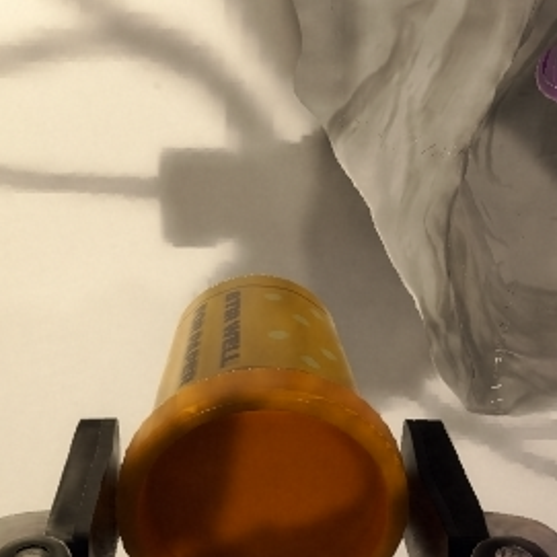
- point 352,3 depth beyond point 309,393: 11.1 centimetres.
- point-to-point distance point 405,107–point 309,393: 12.0 centimetres.
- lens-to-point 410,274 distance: 25.0 centimetres.
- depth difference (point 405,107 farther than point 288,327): 7.0 centimetres.
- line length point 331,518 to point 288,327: 3.6 centimetres.
